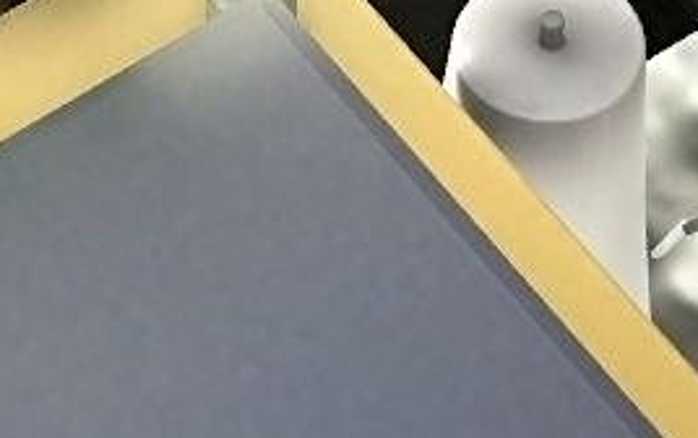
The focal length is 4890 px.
point x=243, y=139 observed depth: 1.42 m
d(point x=157, y=121, point x=128, y=181): 0.02 m
point x=27, y=136 range from camera: 1.42 m
point x=308, y=165 range from camera: 1.42 m
point x=128, y=181 range from camera: 1.41 m
point x=477, y=301 camera range: 1.39 m
point x=636, y=69 distance from viewpoint: 1.59 m
point-to-point distance point x=636, y=69–point x=308, y=165: 0.21 m
